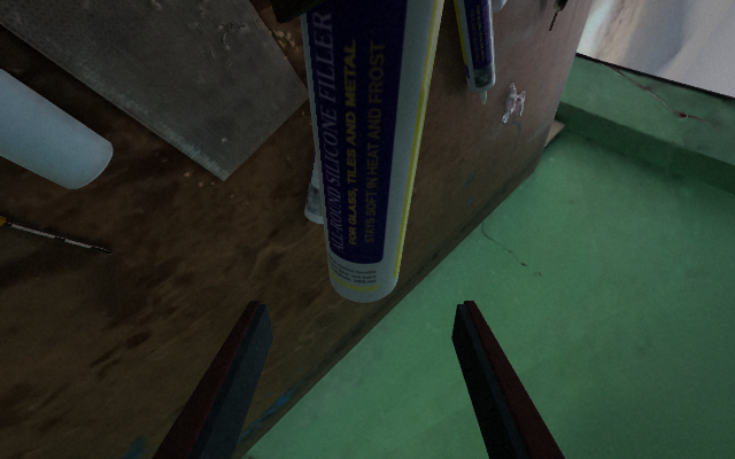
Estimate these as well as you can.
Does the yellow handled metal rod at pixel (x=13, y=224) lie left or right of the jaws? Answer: Left.
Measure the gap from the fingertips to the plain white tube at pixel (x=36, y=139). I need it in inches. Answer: 9.4 in.
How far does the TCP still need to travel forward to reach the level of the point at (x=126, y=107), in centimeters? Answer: 16.6 cm.
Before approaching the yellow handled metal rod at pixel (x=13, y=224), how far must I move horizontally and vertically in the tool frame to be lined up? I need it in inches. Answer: 11.1 in left, then 0.6 in down.
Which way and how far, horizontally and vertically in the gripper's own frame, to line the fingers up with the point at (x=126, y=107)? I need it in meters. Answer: 0.198 m left, then 0.067 m up.
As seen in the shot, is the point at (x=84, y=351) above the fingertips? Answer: No.
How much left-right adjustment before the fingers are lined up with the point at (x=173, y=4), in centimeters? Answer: 14.9 cm left.
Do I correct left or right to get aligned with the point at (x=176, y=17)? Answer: Left.
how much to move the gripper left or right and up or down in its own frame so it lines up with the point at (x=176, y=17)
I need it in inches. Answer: 5.9 in left, then 5.2 in up.
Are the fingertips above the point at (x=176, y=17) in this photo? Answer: No.
